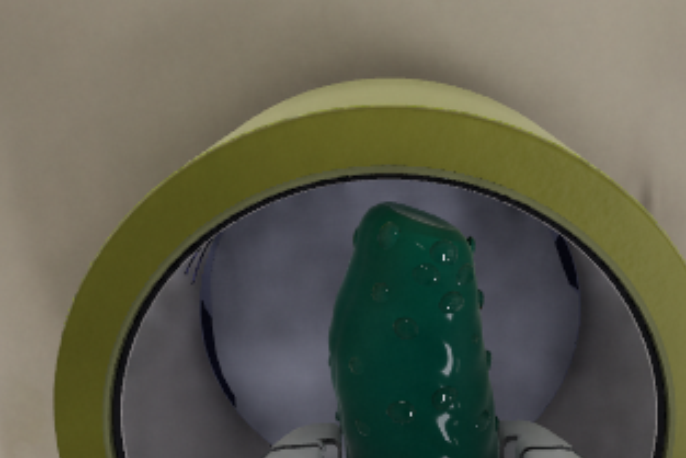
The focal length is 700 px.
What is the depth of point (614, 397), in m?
0.122
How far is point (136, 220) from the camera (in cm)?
9.3
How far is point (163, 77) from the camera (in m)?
0.133
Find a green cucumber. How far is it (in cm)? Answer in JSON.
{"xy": [386, 334], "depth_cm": 8.3}
